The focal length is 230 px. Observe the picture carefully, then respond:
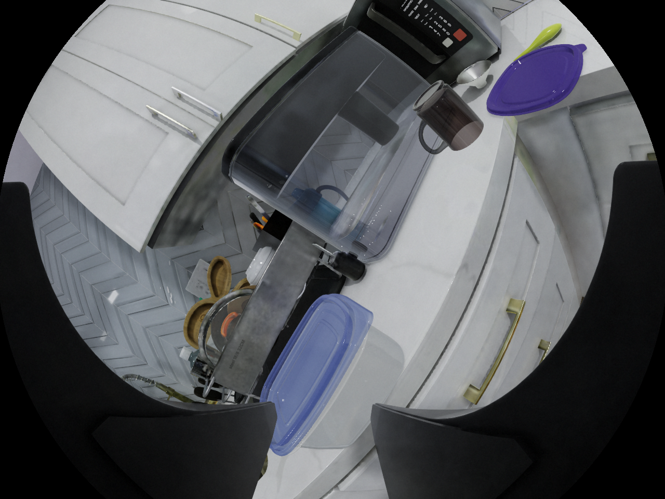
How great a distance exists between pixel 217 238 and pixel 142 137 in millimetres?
419

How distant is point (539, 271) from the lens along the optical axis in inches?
10.62

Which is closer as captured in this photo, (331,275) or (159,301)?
(331,275)

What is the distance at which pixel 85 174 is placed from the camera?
288 millimetres

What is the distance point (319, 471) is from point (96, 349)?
1.053 meters

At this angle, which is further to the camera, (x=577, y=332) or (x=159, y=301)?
(x=159, y=301)

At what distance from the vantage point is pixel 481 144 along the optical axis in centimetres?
24.5

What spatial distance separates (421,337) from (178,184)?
1.585ft

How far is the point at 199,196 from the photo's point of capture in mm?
512

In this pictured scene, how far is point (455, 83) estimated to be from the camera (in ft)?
1.407

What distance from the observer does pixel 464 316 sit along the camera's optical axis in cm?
21.9

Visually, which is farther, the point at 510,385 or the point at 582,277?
the point at 582,277

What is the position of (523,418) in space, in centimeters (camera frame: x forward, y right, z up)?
(1.5, 2.2, -2.0)

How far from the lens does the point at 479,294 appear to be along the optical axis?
0.716 feet

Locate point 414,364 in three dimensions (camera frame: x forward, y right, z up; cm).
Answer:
(18.6, 7.5, -10.5)

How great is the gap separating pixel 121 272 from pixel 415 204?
3.063ft

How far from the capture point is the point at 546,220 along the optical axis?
0.907 ft
